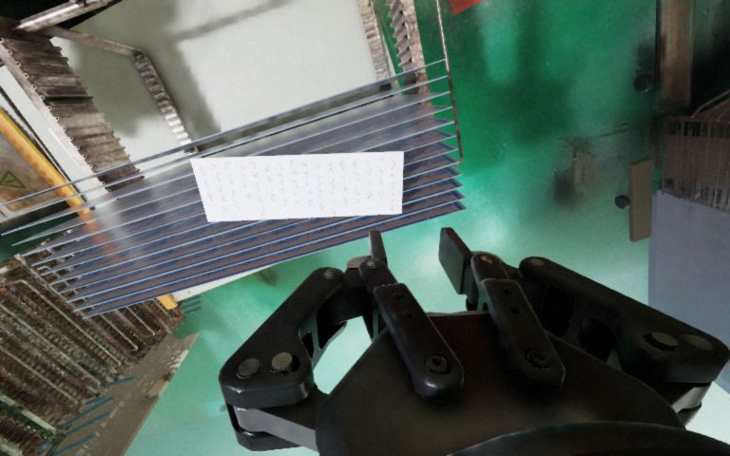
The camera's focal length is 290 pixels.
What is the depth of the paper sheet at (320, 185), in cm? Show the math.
Actual size: about 21.4 cm
Opposite edges: (199, 190), (402, 183)
Size in pixels = sqrt((402 - 199)^2 + (190 - 183)^2) = 203 px
Distance = focal length * actual size / size in pixels = 290 * 21.4 / 203 = 30.6 cm
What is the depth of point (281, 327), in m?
0.09
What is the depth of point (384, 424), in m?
0.06
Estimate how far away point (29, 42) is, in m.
0.40
